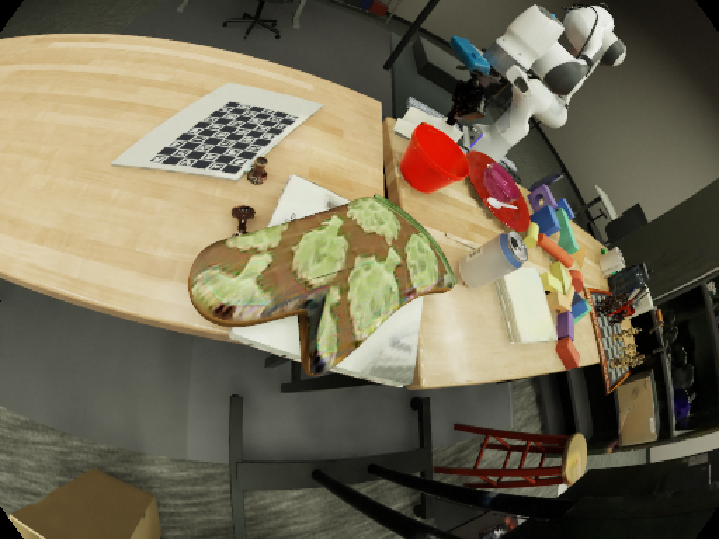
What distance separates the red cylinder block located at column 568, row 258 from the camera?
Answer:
71.9 cm
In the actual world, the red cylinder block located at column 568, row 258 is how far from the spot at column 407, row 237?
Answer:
63.8 cm
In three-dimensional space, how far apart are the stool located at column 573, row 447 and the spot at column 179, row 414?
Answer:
163.6 cm
